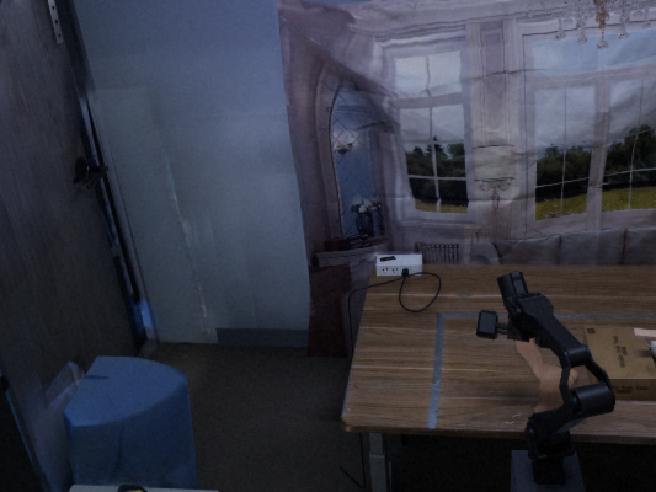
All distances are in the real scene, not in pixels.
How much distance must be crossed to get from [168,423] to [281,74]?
1.33 m

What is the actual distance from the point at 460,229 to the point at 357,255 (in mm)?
335

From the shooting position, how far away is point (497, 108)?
2.18 meters

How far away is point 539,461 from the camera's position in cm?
169.9

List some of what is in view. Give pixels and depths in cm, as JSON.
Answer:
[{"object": "white power strip", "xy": [409, 267], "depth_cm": 246.9}]

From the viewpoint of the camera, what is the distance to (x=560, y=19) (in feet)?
6.85

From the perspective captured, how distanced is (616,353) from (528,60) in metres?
0.78

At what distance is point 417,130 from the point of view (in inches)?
88.11

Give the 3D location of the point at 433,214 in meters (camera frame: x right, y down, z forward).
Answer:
(0.317, -0.094, 2.424)

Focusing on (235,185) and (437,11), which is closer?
(437,11)

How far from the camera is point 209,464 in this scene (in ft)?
10.01

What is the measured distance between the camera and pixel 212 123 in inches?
124.06

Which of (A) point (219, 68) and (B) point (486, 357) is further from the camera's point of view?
(A) point (219, 68)

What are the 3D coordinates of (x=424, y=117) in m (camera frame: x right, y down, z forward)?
(0.261, -0.351, 2.202)

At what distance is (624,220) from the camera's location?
2.37 meters

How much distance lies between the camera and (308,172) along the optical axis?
93.88 inches

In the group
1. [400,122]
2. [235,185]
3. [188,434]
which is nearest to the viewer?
[400,122]

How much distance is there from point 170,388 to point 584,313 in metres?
1.31
